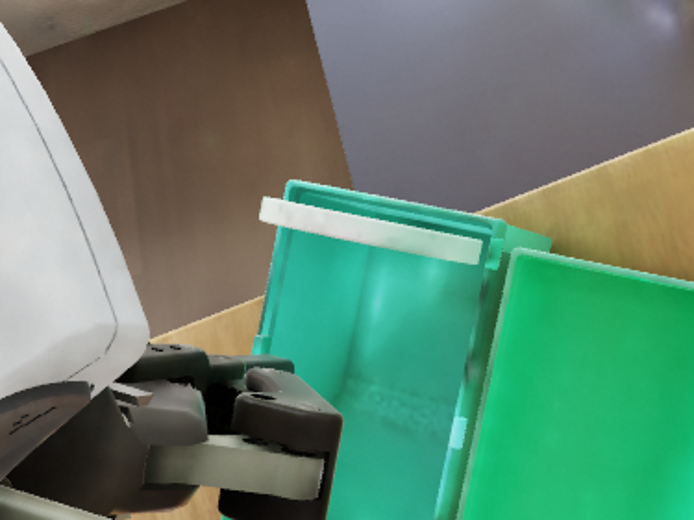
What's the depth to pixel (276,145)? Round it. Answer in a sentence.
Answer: The estimated depth of pixel (276,145) from the camera is 65 inches.
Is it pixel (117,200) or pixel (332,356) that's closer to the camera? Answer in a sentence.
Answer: Of the two, pixel (117,200) and pixel (332,356), the one nearest the camera is pixel (332,356).
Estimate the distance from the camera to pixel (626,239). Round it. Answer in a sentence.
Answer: The camera's distance to pixel (626,239) comes out to 17 inches.
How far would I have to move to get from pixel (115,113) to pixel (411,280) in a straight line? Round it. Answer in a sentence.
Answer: The real-world distance between pixel (115,113) and pixel (411,280) is approximately 55 inches.
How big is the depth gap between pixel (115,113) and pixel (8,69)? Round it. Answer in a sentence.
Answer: Pixel (115,113) sits deeper in the scene than pixel (8,69), by 64 inches.
